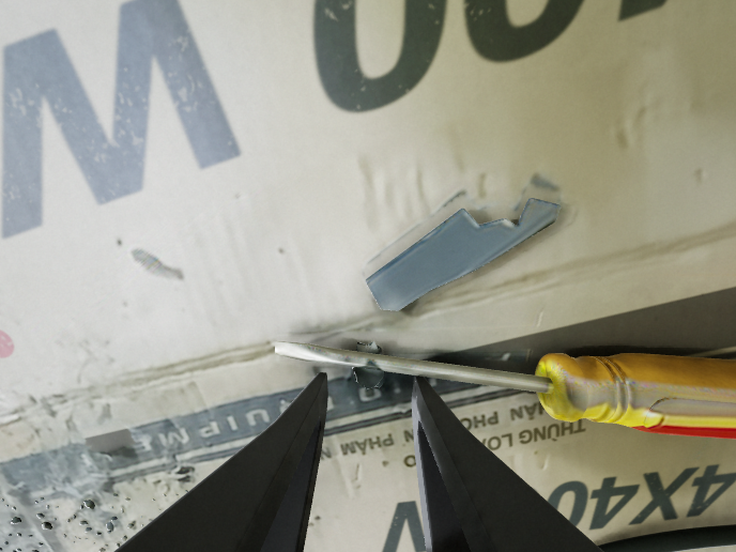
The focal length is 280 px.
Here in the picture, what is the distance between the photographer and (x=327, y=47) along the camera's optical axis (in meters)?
0.087

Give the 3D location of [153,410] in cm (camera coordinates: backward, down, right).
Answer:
(-11.7, 5.6, -8.8)

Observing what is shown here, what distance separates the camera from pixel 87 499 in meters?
0.128

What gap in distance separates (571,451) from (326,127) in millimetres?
161

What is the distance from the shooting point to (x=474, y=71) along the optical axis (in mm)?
87

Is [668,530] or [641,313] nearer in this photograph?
[641,313]

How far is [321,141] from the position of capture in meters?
0.093

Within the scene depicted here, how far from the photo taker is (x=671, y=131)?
0.089 meters

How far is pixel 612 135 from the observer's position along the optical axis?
8.9 centimetres

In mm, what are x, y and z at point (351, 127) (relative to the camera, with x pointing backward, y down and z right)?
(-92, -47, -5)

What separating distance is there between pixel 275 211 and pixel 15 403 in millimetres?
136

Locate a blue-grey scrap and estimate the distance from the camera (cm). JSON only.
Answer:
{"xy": [449, 239], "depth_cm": 9.4}

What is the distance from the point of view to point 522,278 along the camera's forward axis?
0.100 meters

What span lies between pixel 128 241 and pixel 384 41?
108mm

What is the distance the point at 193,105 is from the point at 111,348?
95 millimetres

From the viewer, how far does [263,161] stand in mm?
95

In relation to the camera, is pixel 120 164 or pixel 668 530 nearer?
pixel 120 164
